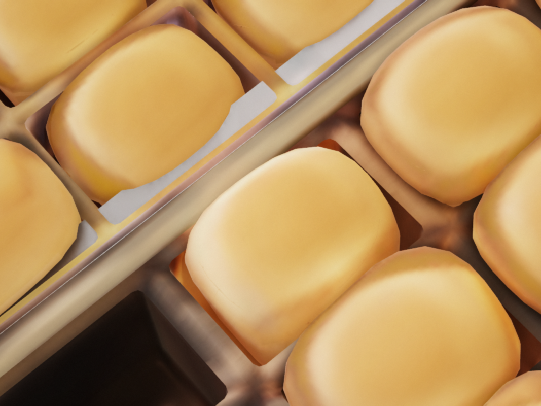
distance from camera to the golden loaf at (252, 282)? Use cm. 41.3
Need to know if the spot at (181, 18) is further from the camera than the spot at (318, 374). Yes.
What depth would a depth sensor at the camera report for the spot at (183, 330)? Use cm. 42.2
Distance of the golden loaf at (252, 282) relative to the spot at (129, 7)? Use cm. 10.6
